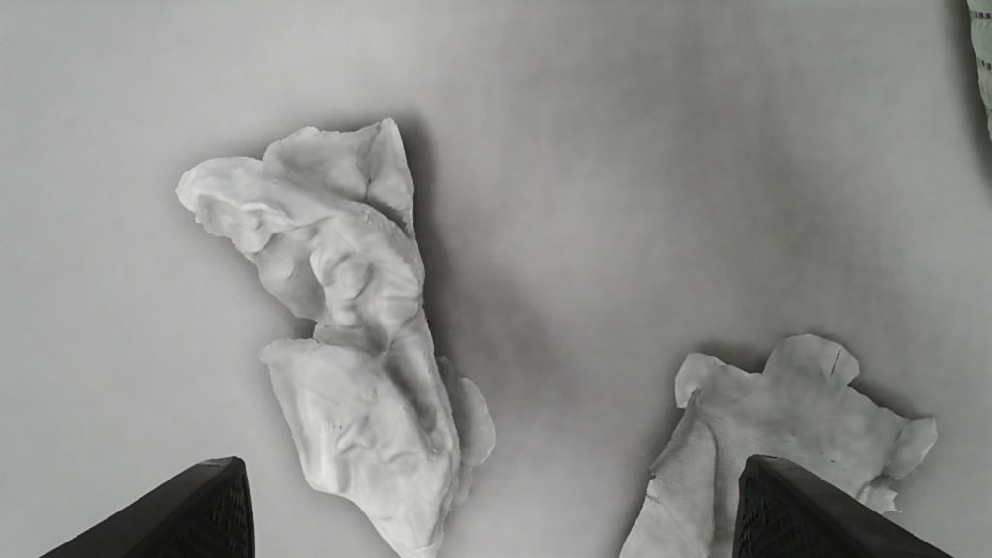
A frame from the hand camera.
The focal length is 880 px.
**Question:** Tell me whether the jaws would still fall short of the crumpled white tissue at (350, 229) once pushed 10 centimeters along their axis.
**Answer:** No.

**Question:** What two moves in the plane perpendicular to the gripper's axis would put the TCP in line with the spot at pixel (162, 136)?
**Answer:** 7.6 centimeters left; 4.1 centimeters up.

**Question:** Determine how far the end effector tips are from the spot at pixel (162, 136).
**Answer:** Roughly 12.9 centimeters.

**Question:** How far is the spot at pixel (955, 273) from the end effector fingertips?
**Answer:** Roughly 14.5 centimeters.

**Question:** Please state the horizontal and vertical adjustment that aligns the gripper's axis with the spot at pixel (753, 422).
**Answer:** 6.1 centimeters right; 2.5 centimeters down.

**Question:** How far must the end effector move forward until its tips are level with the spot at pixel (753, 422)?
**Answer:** Roughly 8.7 centimeters.

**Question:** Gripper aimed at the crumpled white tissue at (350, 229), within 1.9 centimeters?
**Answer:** No.

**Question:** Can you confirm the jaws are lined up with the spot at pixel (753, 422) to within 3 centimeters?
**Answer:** No.

